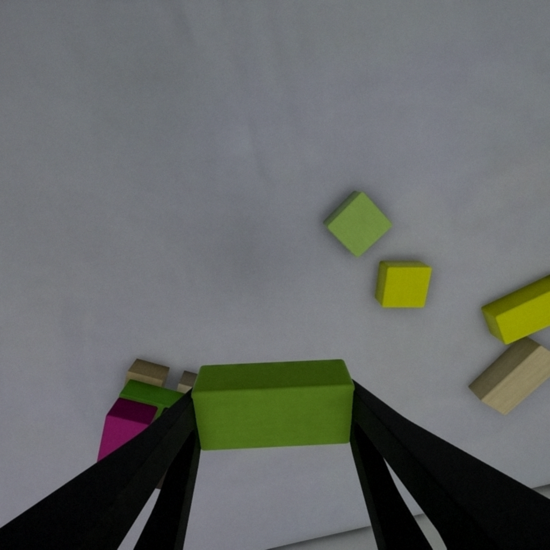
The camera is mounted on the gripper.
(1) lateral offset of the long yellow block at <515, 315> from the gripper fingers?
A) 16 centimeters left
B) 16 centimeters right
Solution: B
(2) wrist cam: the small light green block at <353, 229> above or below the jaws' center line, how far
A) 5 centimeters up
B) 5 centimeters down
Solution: A
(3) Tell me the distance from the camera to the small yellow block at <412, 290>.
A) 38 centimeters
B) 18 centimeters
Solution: B
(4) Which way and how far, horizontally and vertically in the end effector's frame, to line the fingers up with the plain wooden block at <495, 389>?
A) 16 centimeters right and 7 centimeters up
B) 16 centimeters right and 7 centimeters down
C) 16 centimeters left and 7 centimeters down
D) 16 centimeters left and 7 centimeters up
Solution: B
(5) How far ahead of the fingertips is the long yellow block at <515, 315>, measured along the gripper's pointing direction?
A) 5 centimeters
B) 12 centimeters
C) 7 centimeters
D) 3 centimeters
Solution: C
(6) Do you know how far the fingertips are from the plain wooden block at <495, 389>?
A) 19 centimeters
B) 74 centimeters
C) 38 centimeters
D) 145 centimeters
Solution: A
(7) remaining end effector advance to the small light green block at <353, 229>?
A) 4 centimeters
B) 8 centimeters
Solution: B
